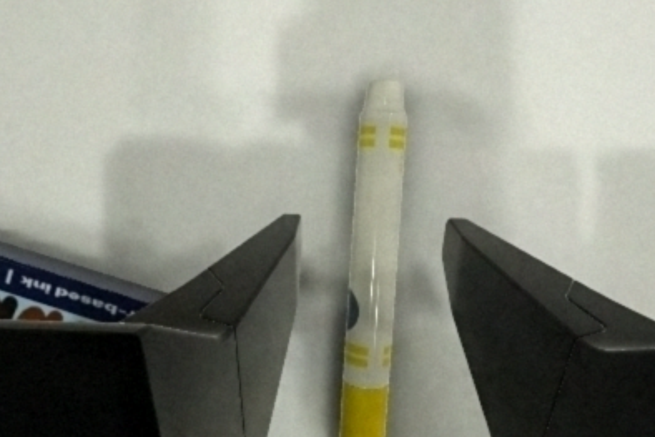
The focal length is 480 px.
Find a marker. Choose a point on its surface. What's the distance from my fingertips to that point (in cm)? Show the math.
Where the fingertips would meet: pixel (372, 237), depth ≈ 11.2 cm
Marker: pixel (384, 133), depth ≈ 14.1 cm
Forward = object depth - fingertip depth = 14.1 - 11.2 = 2.9 cm
Right of the fingertips ≈ 0.7 cm
Down from the fingertips ≈ -2.8 cm
Total distance = sqrt(forward^2 + right^2 + down^2) = sqrt(2.9^2 + 0.7^2 + (-2.8)^2) = 4.1 cm
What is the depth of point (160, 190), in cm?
16.1
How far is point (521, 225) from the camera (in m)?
0.154
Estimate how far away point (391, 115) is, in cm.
14.1
